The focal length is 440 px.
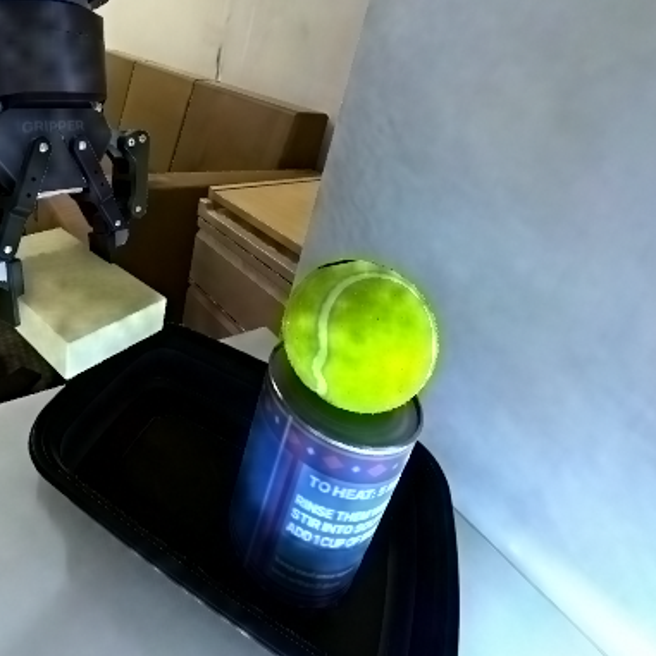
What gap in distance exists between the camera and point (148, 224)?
903mm

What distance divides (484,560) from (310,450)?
0.176m

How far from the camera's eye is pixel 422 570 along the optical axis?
0.927 ft

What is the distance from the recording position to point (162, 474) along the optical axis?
0.292 m

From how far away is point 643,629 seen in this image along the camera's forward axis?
0.317 meters

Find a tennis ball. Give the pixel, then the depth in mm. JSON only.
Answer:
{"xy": [381, 324], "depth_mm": 193}

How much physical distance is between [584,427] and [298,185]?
83.4 centimetres

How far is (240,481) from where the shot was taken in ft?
0.882

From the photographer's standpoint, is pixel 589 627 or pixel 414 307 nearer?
pixel 414 307

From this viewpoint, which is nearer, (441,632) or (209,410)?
(441,632)

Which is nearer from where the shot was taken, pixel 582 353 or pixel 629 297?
pixel 629 297

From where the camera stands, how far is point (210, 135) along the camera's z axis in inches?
54.11

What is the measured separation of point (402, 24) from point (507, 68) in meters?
0.077

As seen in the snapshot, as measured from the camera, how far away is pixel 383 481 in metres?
0.231

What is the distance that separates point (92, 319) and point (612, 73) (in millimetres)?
283

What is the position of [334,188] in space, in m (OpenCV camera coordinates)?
(0.003, -0.117, 0.352)

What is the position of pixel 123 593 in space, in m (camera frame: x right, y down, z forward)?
(-0.108, 0.124, 0.245)

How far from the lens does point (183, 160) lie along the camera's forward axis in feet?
4.907

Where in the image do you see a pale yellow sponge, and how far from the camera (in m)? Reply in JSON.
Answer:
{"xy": [104, 305], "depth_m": 0.222}
